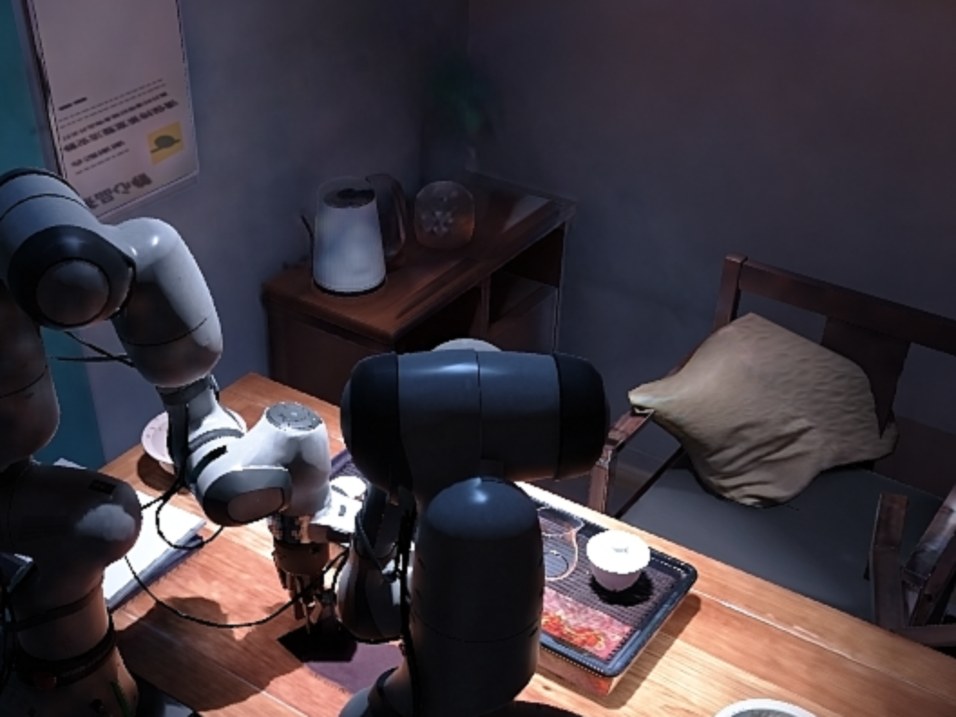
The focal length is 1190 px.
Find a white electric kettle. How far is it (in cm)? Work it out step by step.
Position in the image: (359, 248)
Endpoints: (360, 179), (360, 296)
Size in the image = 296 − 179 = 117 px
Physical size ≈ 22.9 cm
Depth = focal length × physical size ÷ size in the image = 1190 × 22.9 ÷ 117 = 232.9 cm
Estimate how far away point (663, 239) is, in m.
2.702
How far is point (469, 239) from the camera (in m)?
2.607
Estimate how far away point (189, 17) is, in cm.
203.4
